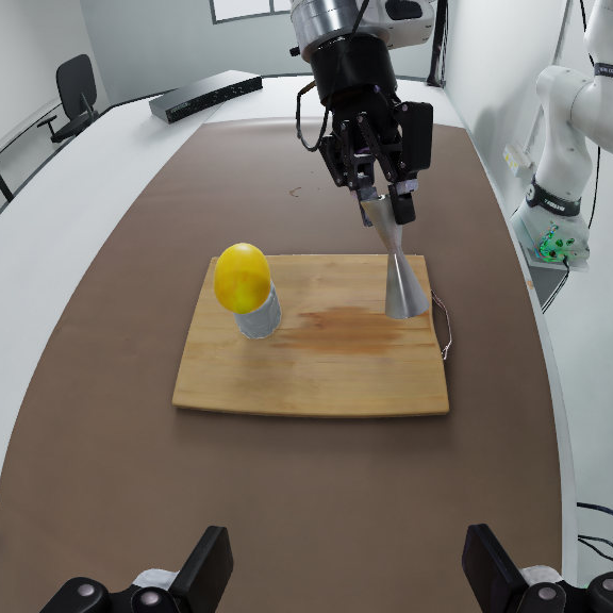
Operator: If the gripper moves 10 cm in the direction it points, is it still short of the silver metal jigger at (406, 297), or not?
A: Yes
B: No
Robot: A: Yes
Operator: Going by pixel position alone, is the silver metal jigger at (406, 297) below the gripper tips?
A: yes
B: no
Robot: B: no
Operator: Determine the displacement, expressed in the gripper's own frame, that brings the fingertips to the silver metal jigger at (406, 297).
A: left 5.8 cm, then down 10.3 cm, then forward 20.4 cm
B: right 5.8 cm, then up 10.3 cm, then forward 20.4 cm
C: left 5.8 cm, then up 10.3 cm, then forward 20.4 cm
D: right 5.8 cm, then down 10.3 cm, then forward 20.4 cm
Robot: B: right 5.8 cm, then up 10.3 cm, then forward 20.4 cm
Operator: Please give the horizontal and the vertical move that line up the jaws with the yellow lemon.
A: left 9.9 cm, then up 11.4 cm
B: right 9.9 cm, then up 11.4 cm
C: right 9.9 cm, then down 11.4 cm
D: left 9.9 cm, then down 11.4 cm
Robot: A: left 9.9 cm, then up 11.4 cm
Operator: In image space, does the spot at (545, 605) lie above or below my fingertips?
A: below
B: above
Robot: A: below
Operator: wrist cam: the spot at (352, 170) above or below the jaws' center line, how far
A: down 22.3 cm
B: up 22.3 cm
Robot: B: up 22.3 cm
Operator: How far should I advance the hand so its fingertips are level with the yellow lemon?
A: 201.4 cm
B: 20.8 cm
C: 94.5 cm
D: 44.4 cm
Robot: B: 20.8 cm
